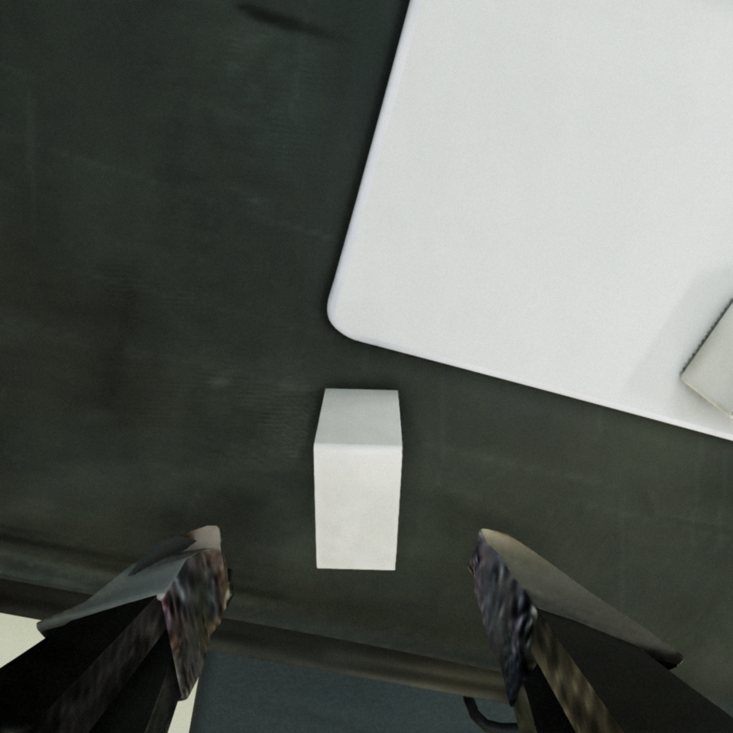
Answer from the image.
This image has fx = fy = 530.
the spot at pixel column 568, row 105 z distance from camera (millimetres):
123
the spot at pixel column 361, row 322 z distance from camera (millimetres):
144
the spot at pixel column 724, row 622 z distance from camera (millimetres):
192
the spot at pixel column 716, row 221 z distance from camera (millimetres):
132
